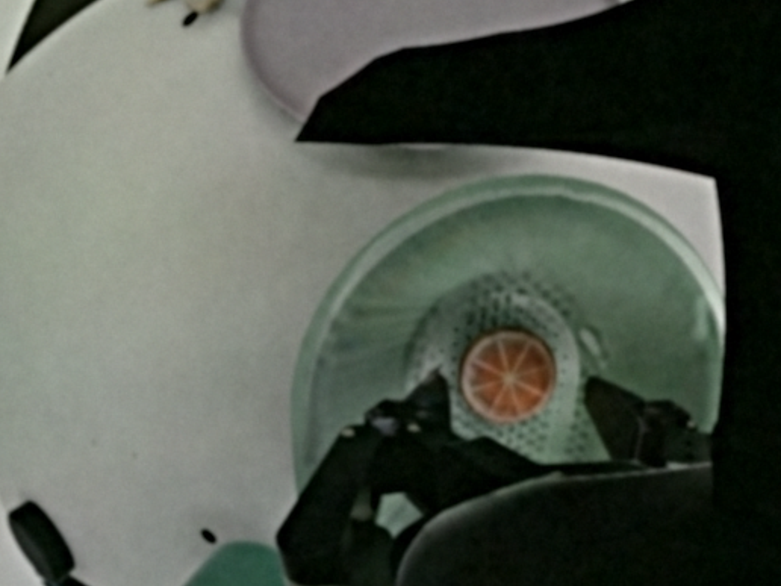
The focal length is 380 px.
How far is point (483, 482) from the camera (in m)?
0.08
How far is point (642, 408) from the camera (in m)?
0.13
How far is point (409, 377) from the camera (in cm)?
21.9
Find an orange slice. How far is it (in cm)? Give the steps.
Position in the image: (500, 389)
Opposite edges: (458, 374), (556, 374)
Span in pixels = 556 - 458 = 98 px
Actual span ≈ 5.5 cm
Distance from the camera = focal length · actual span / span in pixels = 380 · 5.5 / 98 = 21.3 cm
